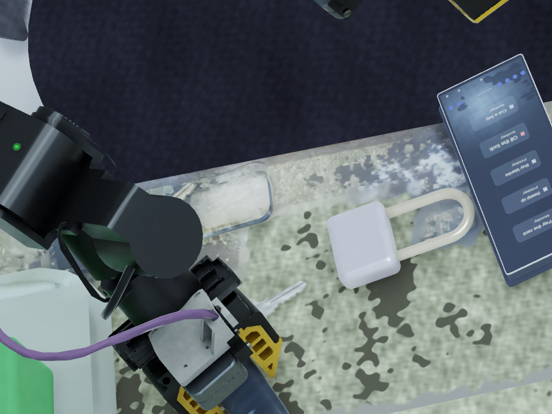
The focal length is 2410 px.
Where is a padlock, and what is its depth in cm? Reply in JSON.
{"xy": [370, 257], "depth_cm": 179.7}
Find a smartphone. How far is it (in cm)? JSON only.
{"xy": [523, 139], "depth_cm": 179.7}
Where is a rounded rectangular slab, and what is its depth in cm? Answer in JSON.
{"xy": [239, 208], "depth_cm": 187.5}
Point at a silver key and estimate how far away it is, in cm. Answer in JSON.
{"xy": [287, 294], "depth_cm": 183.1}
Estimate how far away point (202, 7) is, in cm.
250.3
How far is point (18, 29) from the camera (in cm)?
258.5
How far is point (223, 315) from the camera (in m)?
1.742
